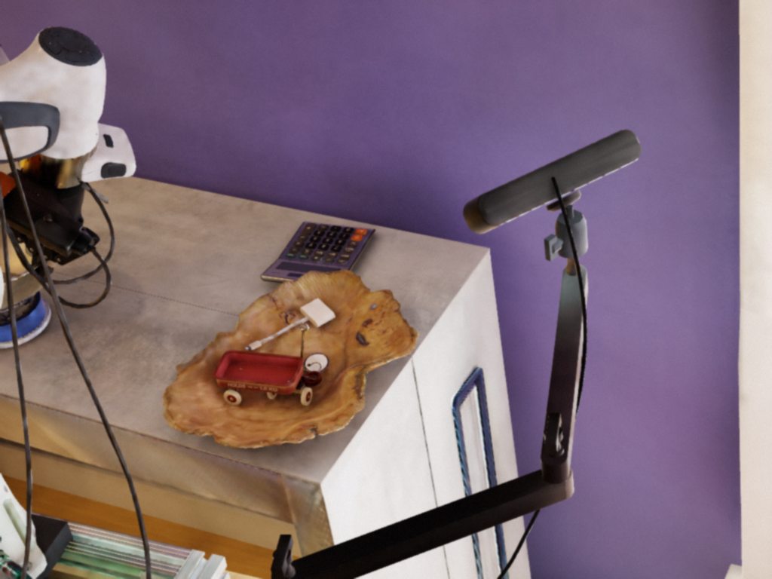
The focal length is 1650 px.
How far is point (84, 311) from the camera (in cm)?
210.8
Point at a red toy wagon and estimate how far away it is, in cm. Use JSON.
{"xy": [278, 372], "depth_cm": 190.2}
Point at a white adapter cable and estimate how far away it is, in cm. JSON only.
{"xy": [312, 309], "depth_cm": 198.5}
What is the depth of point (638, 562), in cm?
241.1
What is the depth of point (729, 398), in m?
2.131
